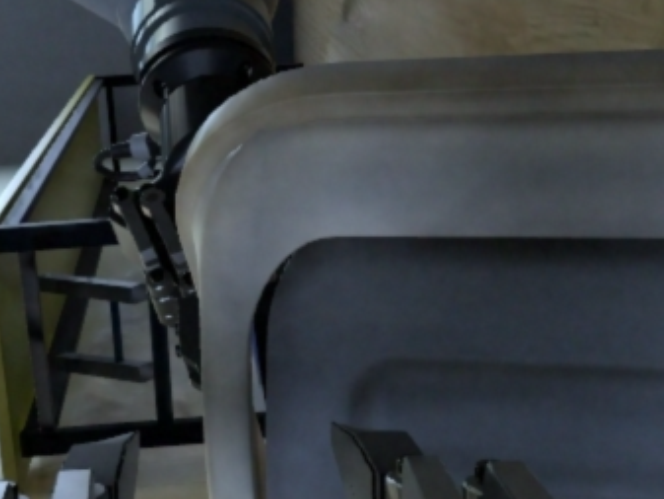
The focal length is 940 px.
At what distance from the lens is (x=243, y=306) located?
0.807 ft

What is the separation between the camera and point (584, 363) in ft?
0.814

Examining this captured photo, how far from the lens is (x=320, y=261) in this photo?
0.261m

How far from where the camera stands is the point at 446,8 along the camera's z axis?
150.8 centimetres

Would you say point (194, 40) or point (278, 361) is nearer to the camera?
point (278, 361)

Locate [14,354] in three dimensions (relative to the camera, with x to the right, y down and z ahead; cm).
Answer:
(-51.8, 17.2, 150.9)

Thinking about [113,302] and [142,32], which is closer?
[142,32]

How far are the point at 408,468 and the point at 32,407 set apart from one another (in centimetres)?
157.7

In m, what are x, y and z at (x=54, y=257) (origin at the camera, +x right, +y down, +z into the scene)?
(-0.601, 0.019, 1.996)

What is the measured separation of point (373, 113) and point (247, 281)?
0.177 feet

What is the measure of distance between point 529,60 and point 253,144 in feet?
0.237

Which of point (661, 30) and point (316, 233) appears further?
point (661, 30)

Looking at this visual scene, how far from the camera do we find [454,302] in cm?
25.4

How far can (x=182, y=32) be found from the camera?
0.426 metres

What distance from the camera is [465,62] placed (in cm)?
23.9

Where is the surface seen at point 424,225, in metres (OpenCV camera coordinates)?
(0.023, -0.006, 0.238)

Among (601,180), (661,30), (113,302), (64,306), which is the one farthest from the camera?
(64,306)

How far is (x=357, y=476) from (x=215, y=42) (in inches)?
10.73

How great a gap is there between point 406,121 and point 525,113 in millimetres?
28

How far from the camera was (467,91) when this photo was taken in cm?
23.2

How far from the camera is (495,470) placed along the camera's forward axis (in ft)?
0.507

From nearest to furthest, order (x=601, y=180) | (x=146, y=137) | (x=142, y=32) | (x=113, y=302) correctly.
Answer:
(x=601, y=180) → (x=142, y=32) → (x=146, y=137) → (x=113, y=302)

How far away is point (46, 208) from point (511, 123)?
181.0 centimetres
